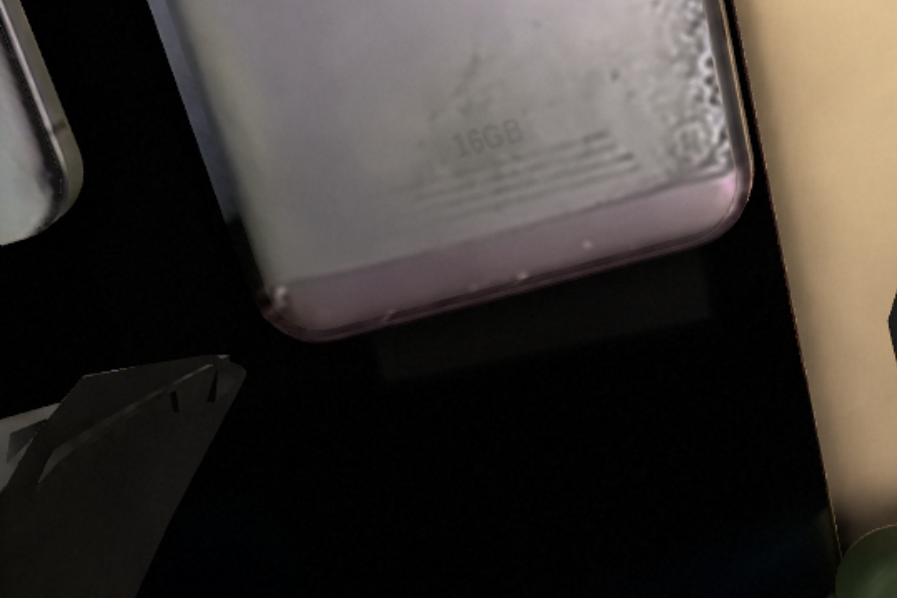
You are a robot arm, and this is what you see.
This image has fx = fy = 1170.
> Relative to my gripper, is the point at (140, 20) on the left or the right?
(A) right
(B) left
(B)
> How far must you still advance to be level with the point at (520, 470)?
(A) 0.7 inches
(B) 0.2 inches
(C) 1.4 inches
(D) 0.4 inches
(C)
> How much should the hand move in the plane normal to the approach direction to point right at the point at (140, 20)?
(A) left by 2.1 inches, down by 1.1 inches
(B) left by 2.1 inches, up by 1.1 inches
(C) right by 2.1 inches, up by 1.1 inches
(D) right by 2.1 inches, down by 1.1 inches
(B)
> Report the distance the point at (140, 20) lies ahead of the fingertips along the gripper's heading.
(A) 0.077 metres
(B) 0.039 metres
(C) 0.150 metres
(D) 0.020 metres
(B)
